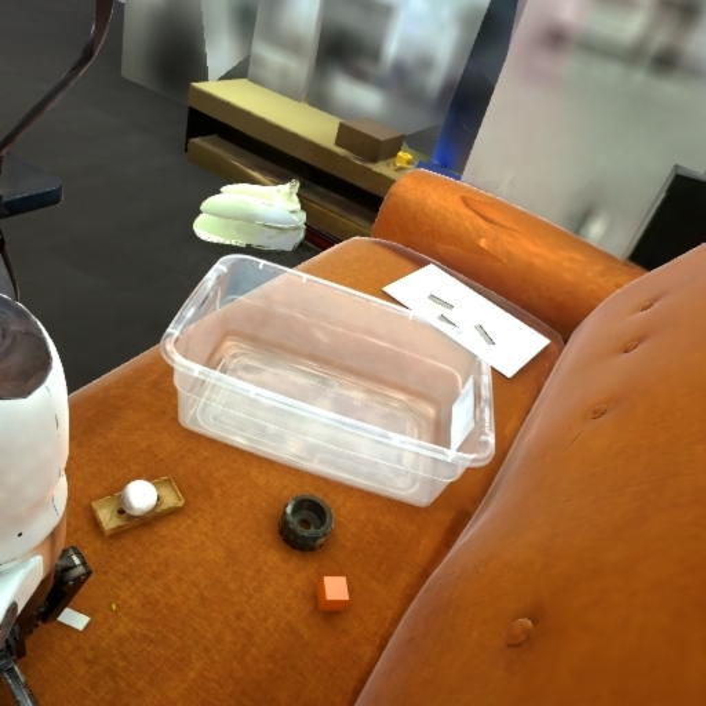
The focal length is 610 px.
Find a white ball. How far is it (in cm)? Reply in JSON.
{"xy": [144, 501], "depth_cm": 63.3}
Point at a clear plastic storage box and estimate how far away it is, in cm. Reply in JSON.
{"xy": [363, 363], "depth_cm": 92.0}
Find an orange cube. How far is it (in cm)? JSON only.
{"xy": [334, 600], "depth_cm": 62.2}
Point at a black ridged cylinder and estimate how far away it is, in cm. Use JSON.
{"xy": [310, 505], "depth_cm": 70.5}
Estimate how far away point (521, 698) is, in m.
0.374
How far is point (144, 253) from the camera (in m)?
1.917
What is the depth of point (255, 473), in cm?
74.4
